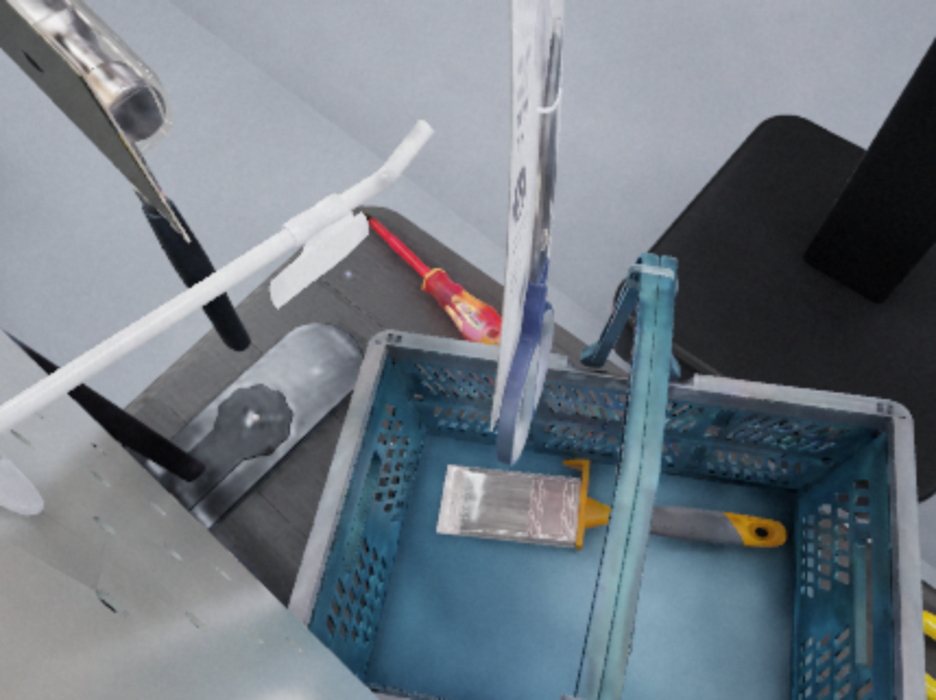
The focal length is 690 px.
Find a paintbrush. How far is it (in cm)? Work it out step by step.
Location: (522, 498)
Edge pixels: (520, 542), (528, 473)
Size in pixels = sqrt((528 - 520)^2 + (542 - 473)^2) = 69 px
Real size ≈ 4.9 cm
Distance from the camera = focal length * real size / size in pixels = 690 * 4.9 / 69 = 49.0 cm
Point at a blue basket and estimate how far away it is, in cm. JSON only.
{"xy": [646, 672], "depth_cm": 46.0}
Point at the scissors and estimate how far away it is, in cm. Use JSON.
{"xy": [535, 44], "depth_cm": 19.0}
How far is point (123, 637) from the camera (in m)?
0.10
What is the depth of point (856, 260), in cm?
109.2
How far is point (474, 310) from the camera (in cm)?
54.4
